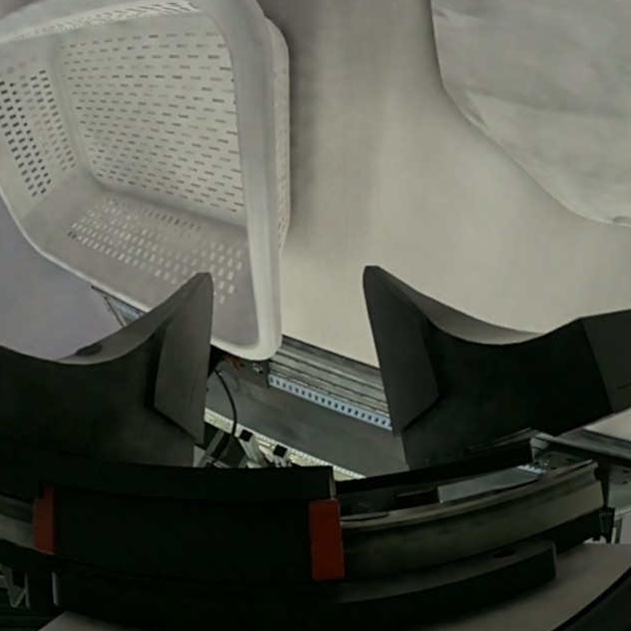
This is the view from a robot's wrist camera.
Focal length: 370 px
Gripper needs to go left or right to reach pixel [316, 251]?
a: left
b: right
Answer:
b
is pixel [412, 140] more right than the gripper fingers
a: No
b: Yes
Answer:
b
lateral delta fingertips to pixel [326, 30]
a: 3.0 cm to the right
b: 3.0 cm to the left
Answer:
a
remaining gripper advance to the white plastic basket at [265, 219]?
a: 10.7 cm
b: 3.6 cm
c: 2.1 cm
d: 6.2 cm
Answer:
b
